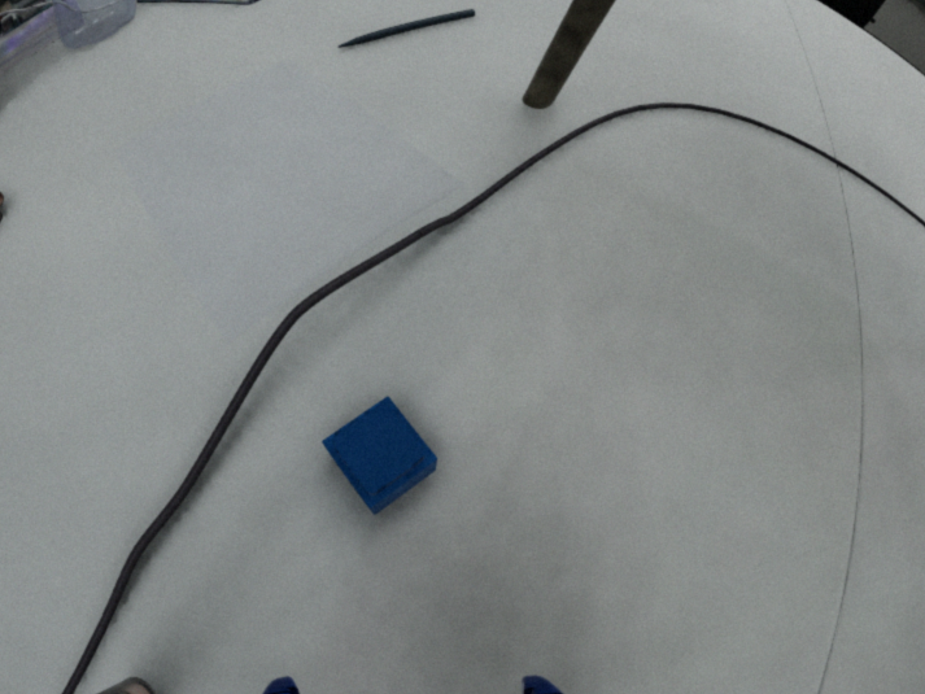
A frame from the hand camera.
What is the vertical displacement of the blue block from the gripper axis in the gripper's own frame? up 0.052 metres
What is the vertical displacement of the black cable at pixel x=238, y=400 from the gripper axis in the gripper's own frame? up 0.067 metres
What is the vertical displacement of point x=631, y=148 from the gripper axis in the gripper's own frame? up 0.223 metres
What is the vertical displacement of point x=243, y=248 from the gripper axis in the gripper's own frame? up 0.139 metres
